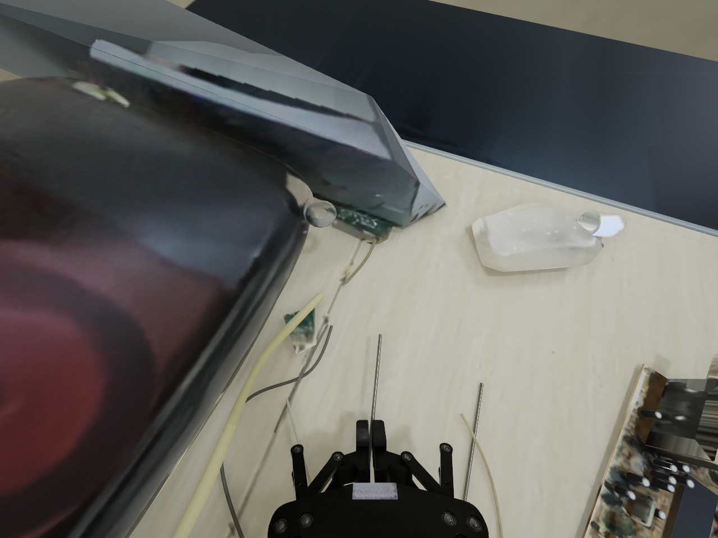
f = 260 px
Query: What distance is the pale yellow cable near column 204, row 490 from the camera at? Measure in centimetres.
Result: Roughly 14.4 cm.
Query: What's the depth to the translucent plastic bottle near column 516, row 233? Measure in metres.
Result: Roughly 0.237 m from the viewpoint.
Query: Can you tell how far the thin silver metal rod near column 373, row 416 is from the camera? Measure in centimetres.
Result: The thin silver metal rod near column 373, row 416 sits about 17.8 cm away.
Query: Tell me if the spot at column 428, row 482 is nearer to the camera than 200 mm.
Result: Yes.
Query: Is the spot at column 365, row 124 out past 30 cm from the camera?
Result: No.
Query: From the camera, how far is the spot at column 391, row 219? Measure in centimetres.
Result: Somewhere near 24.0 cm.
